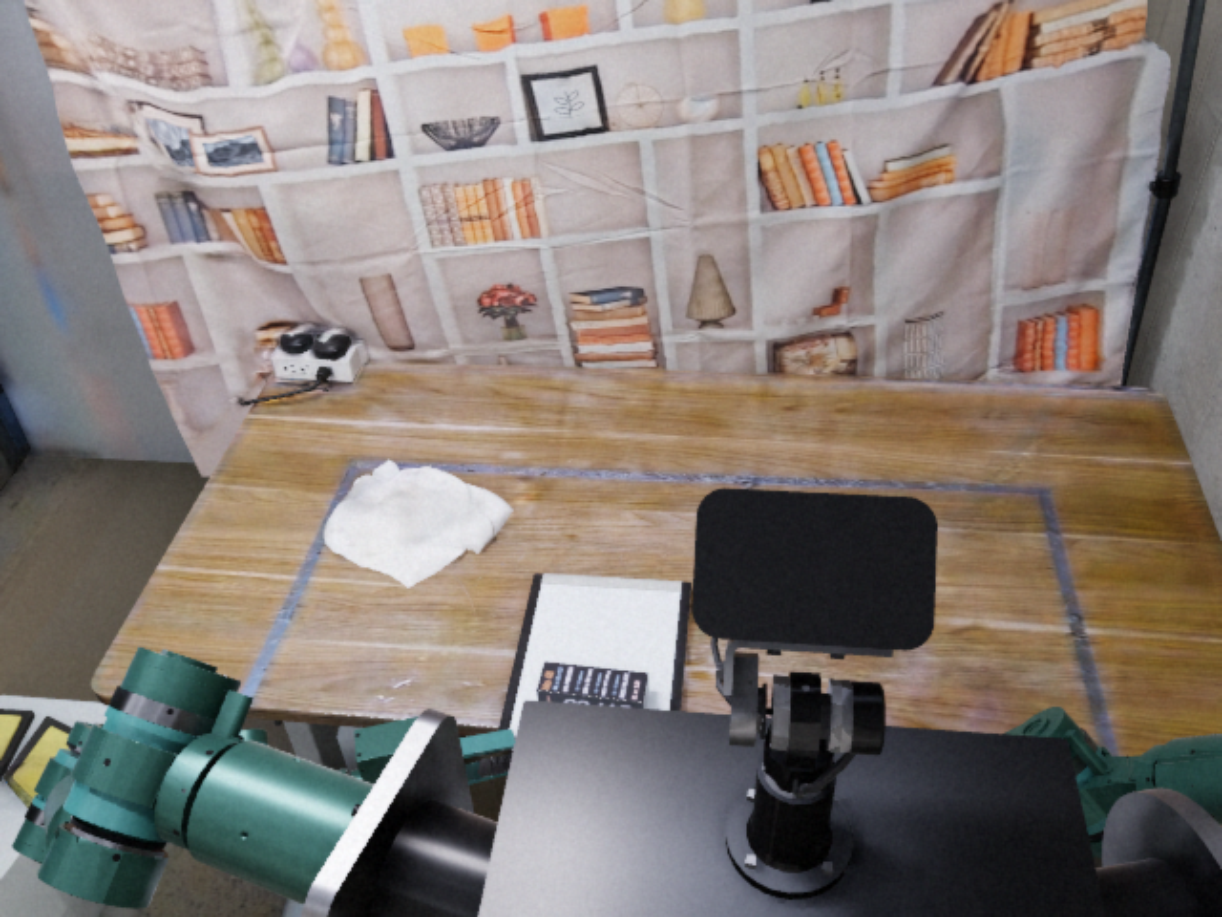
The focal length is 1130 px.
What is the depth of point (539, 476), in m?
1.727
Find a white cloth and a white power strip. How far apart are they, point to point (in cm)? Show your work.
White cloth: at (403, 535), depth ≈ 163.5 cm
White power strip: at (333, 367), depth ≈ 190.8 cm
Gap across the image ≈ 31.3 cm
Depth gap = 190.8 − 163.5 = 27.3 cm
Straight-line distance = √(gap across the image² + depth gap²) = √(31.3² + 27.3²) = 41.5 cm
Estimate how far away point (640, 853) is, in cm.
61.3
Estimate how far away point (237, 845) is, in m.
0.703
